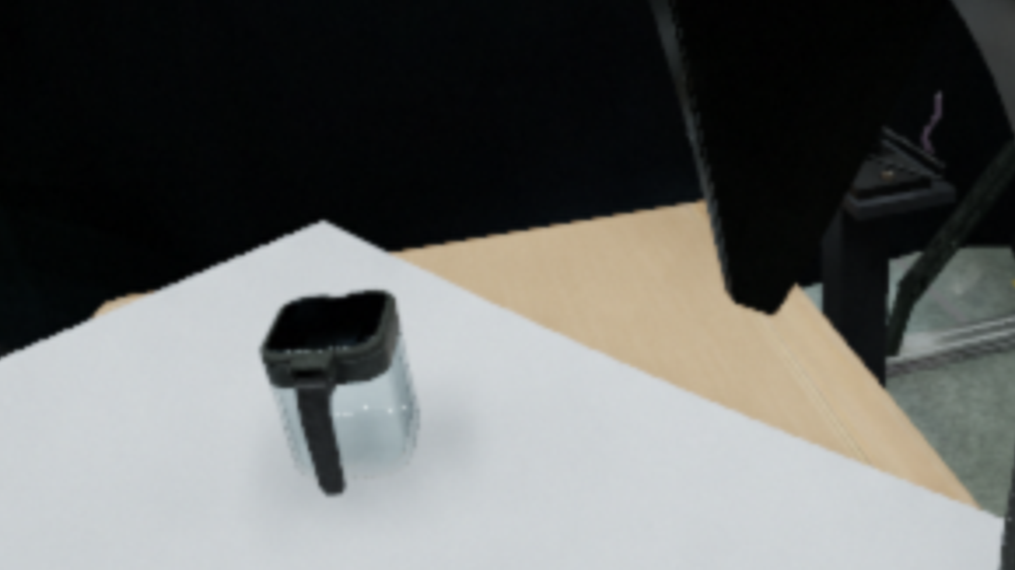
Longest visible extent of the clear glass jar at column 355, row 407?
11.4 cm.
depth of the clear glass jar at column 355, row 407
53.4 cm.
